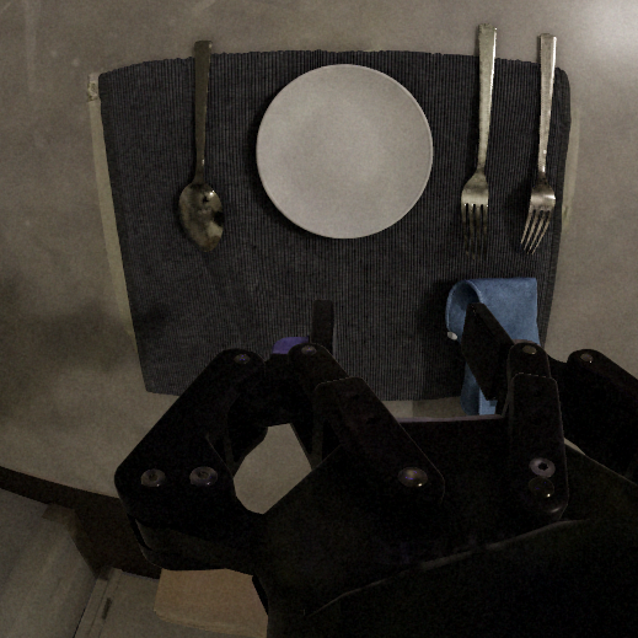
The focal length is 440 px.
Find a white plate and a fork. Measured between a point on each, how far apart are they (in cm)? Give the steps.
White plate: at (350, 133), depth ~ 34.0 cm
Fork: at (542, 198), depth ~ 34.1 cm
Difference in the image plane ~ 17.0 cm
Depth difference = 34.1 - 34.0 = 0.1 cm
Total distance = sqrt(difference in the image plane**2 + depth difference**2) = sqrt(17.0**2 + 0.1**2) = 17.0 cm
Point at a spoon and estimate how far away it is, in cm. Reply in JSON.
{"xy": [202, 226], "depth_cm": 35.3}
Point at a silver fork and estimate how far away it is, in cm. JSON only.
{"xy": [487, 31], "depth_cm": 31.3}
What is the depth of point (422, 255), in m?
0.379
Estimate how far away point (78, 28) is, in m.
0.309
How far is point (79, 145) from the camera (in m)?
0.346
